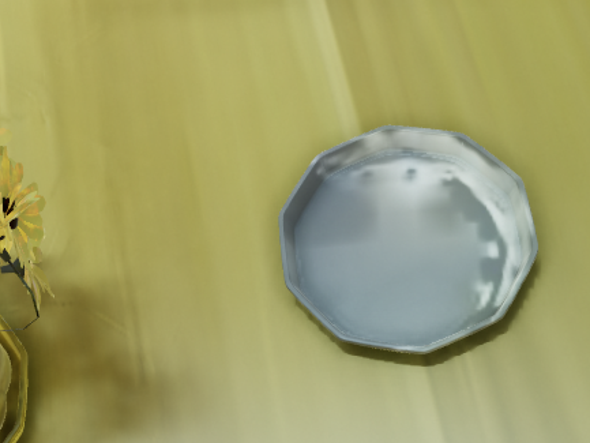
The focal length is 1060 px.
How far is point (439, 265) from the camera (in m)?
0.462
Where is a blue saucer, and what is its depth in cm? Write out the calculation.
Pixel: (418, 220)
Edges: (288, 289), (524, 188)
Apparent span = √((524 − 288)² + (289 − 188)²) = 257 px
Real span ≈ 11.1 cm
Depth = focal length × real span / apparent span = 1060 × 11.1 / 257 = 45.8 cm
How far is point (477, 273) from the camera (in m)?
0.458
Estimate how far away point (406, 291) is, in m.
0.460
